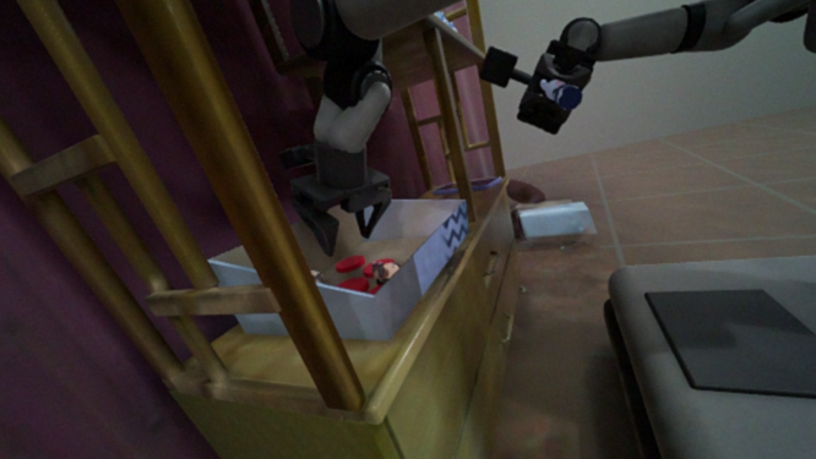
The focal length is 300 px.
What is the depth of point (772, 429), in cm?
28.3
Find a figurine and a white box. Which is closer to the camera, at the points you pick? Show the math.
Figurine: pixel (555, 93), depth ≈ 32.9 cm
White box: pixel (534, 227), depth ≈ 126.7 cm
Depths: 32.9 < 126.7
Closer: figurine
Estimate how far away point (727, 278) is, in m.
0.49
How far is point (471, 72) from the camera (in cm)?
151.8
